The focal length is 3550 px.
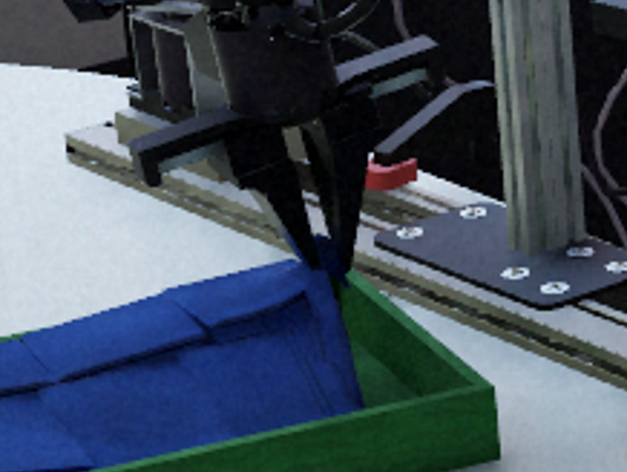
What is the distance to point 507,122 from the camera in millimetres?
1947

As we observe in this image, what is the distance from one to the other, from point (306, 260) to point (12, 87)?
692mm

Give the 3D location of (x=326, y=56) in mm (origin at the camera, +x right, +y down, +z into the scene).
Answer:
(6, -89, 1768)

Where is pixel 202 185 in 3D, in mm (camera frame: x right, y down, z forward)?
(-67, -30, 2148)

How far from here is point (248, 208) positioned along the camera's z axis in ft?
6.899

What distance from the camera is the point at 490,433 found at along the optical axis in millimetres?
1750

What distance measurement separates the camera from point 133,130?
7.292ft

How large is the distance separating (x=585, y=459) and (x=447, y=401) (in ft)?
0.248

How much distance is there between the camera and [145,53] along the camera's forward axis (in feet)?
7.236

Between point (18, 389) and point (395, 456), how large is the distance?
19.5 centimetres

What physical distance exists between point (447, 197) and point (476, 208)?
0.357ft

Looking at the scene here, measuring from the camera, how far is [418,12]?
3.645 meters

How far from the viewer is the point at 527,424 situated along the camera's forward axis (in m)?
1.797

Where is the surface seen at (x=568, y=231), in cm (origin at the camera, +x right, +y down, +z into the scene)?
(14.2, -0.2, 198.0)

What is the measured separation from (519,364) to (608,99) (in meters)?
1.909

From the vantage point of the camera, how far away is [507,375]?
1.863m

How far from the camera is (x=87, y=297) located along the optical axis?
2.039 metres
